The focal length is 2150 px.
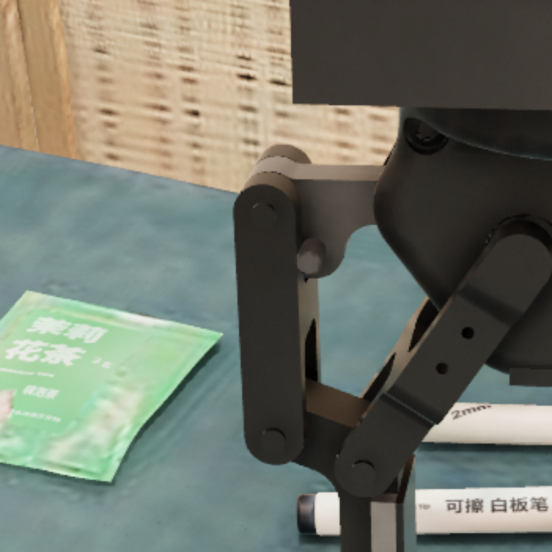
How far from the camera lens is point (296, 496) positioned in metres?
0.757

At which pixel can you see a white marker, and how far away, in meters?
(469, 508), 0.724 meters

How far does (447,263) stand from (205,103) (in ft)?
3.044

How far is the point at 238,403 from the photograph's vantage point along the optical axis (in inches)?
31.66

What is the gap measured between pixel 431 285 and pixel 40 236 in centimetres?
51.7

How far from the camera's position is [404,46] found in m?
0.325

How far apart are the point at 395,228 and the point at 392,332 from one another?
42.9cm

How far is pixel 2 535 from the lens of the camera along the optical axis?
75.1 cm

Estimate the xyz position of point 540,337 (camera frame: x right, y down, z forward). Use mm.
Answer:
(51, 12, 411)

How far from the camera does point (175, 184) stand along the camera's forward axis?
3.075ft

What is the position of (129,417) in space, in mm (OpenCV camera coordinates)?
(-54, 52, 796)

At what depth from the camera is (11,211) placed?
3.050ft

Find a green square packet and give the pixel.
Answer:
(98,387)

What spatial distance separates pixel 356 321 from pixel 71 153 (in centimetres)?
58.7

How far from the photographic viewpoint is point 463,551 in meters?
0.726

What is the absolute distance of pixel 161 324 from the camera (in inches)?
33.16
